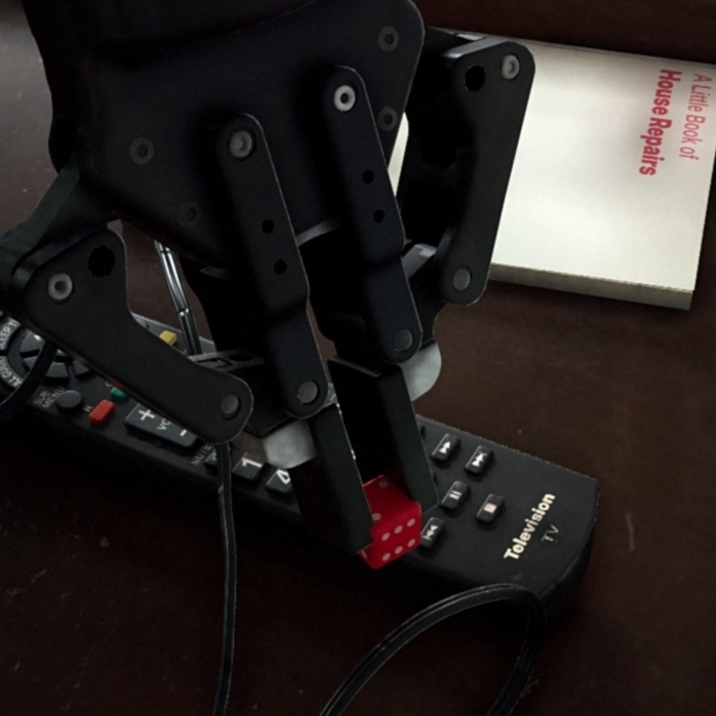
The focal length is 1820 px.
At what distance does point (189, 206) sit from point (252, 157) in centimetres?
1.6

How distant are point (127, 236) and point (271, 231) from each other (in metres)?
0.237

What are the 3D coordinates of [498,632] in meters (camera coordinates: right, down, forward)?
(0.037, 0.073, 0.482)

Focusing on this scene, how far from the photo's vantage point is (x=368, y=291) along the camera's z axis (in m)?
0.389

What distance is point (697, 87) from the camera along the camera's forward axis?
639 millimetres

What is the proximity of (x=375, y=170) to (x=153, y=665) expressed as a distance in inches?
6.45

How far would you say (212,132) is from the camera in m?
0.357

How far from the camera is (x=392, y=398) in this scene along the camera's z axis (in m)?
0.403

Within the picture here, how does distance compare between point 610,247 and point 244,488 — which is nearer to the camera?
point 244,488

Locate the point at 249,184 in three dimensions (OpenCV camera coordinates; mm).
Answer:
(-21, -35, 362)

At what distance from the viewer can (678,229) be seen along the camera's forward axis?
0.584m

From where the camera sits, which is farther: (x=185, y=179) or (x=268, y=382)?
(x=268, y=382)

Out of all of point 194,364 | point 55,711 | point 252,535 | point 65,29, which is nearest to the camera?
point 65,29

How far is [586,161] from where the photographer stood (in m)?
0.610

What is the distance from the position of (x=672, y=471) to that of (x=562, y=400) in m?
0.041

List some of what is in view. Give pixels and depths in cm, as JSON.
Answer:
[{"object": "black cable", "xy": [503, 701], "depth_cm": 45.3}]

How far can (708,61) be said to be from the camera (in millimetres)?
649

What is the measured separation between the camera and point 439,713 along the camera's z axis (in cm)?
46.4
